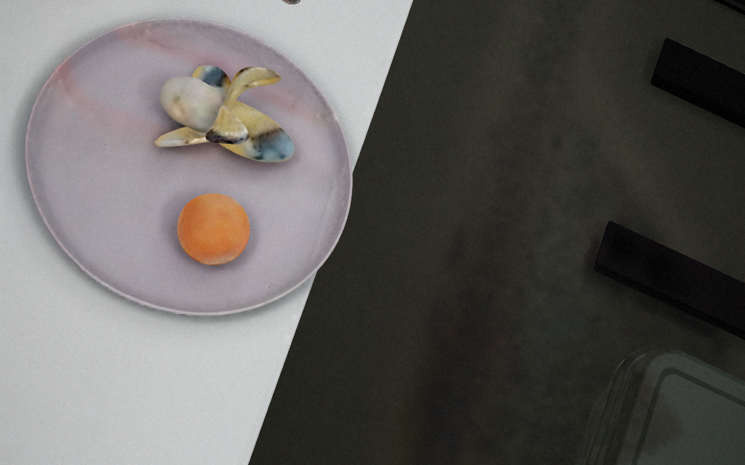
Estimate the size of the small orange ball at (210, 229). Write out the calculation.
Physical size ≈ 5.8 cm
Edges: (177, 229), (250, 229)
Size in pixels = 250 - 177 = 73 px
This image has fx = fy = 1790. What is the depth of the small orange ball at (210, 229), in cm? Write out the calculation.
Depth = focal length × physical size / size in pixels = 1790 × 5.8 / 73 = 142.2 cm
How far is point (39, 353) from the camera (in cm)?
138.8
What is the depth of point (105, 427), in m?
1.379
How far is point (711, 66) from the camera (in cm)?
237.8
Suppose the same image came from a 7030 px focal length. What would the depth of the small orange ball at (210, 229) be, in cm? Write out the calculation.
Depth = focal length × physical size / size in pixels = 7030 × 5.8 / 73 = 558.5 cm
